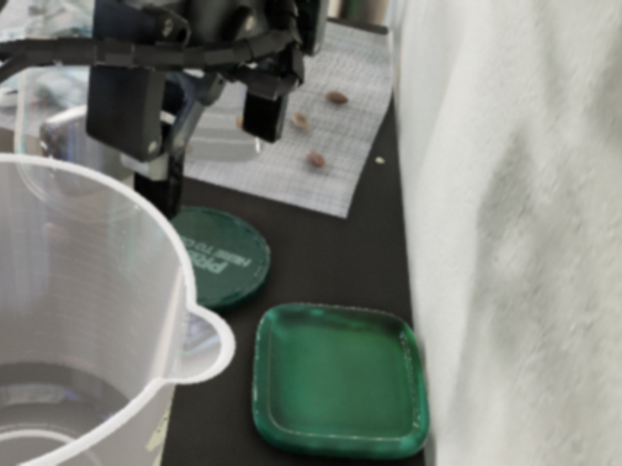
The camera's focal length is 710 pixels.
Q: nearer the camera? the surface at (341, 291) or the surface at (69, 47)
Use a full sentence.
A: Between the surface at (341, 291) and the surface at (69, 47), the one closer to the camera is the surface at (69, 47).
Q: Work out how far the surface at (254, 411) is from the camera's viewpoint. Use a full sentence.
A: In this image, the depth of the surface at (254, 411) is roughly 32.8 centimeters.
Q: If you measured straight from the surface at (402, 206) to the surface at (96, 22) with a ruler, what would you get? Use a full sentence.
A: A string stretched from the surface at (402, 206) to the surface at (96, 22) would measure 27.9 centimeters.
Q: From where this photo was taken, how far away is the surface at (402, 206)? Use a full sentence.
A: The z-distance from the camera to the surface at (402, 206) is 48.8 centimeters.
